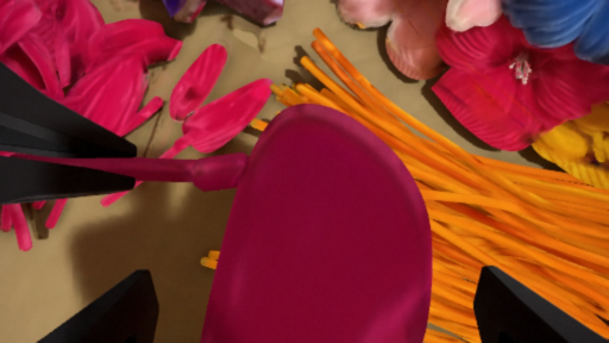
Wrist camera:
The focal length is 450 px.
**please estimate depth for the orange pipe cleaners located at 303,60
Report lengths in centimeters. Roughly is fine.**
Roughly 29 centimeters.

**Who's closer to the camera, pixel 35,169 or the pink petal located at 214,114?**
Pixel 35,169.

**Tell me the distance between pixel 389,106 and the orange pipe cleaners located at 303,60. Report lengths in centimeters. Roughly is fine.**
Roughly 6 centimeters.

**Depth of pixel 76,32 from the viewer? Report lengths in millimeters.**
Roughly 298 millimeters.

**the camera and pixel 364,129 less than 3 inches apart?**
No.

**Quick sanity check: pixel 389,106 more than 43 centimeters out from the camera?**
No.

